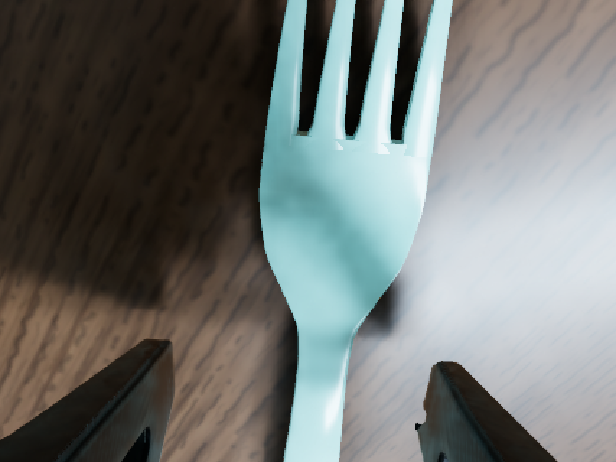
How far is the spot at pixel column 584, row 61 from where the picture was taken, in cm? 8.3 cm.
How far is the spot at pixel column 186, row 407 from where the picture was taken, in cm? 12.0 cm.
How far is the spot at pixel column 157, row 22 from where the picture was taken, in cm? 8.3 cm.
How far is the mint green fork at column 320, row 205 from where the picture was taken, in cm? 9.3 cm.
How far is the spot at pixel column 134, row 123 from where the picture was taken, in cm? 9.1 cm.
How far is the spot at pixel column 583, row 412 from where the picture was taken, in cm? 11.6 cm.
